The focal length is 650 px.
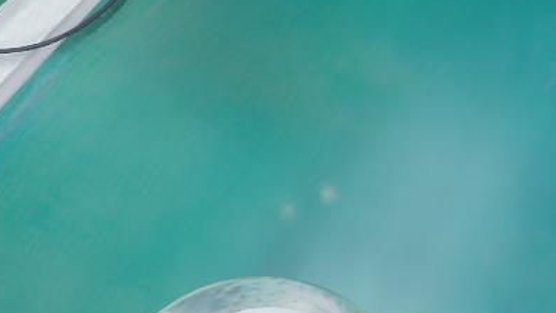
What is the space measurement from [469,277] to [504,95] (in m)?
0.10

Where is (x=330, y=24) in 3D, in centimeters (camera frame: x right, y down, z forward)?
(2.8, -7.1, 35.1)

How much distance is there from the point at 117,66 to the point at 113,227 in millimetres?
90

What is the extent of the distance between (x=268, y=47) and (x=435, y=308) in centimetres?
15.7

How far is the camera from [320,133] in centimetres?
31.9

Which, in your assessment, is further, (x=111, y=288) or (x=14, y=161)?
(x=14, y=161)

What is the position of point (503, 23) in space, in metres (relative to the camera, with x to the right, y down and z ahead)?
(0.122, -0.072, 0.352)

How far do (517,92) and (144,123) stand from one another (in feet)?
0.62

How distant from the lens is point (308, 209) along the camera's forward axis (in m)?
0.30

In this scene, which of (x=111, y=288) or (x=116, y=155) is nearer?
(x=111, y=288)

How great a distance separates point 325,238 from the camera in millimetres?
293

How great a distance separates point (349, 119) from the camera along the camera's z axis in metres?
0.32

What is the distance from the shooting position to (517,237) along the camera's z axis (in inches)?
11.56

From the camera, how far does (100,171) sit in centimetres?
30.8

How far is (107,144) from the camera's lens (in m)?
0.32

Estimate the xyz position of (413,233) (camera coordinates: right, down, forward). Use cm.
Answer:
(6.1, 3.5, 29.4)

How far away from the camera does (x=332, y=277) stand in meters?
0.28

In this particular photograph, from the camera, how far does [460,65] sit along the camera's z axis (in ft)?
1.11

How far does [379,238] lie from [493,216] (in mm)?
54

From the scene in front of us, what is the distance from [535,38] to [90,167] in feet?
0.79
